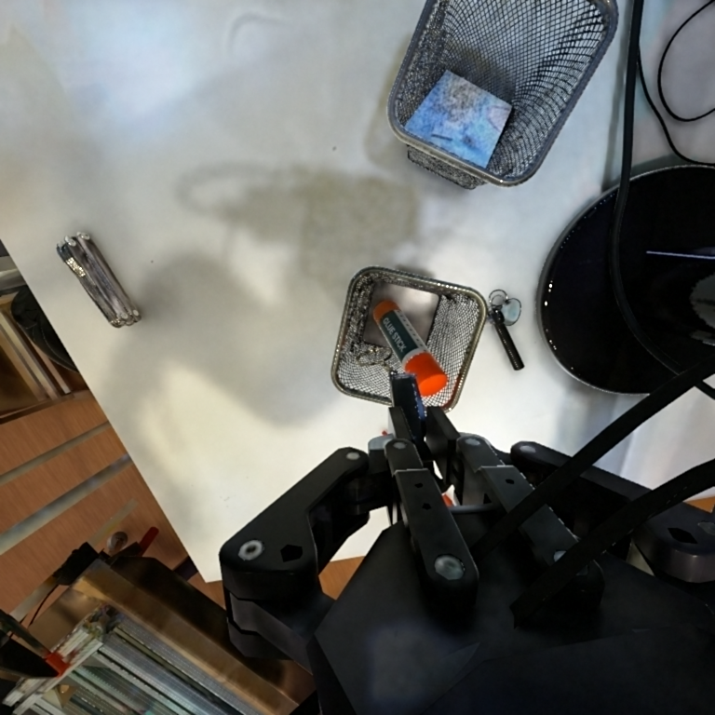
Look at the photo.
**How much further along its pointing direction must the tool tip go to reach the level of the mesh container at x=395, y=289?
(1) 67.0 cm (2) 17.7 cm (3) 34.4 cm (4) 9.1 cm**
2

**Determine the lateral and vertical displacement of the end effector required to align it with the thin black cord at x=659, y=87 in the tool frame.
(1) right by 21.7 cm, up by 22.3 cm (2) right by 21.7 cm, down by 22.3 cm (3) left by 21.7 cm, up by 22.3 cm (4) left by 21.7 cm, down by 22.3 cm**
1

**Distance, please: fingertips to the multitool at x=91, y=276.
(1) 57.9 cm (2) 35.7 cm**
2

**If the hand keeps moving straight where it points, how far until the fingertips are level with the thin black cord at x=659, y=87?
(1) 26.1 cm (2) 14.2 cm (3) 48.0 cm**
2

**gripper axis vs the mesh container at x=395, y=289: inside 4.7 cm?
(1) Yes (2) No**
2

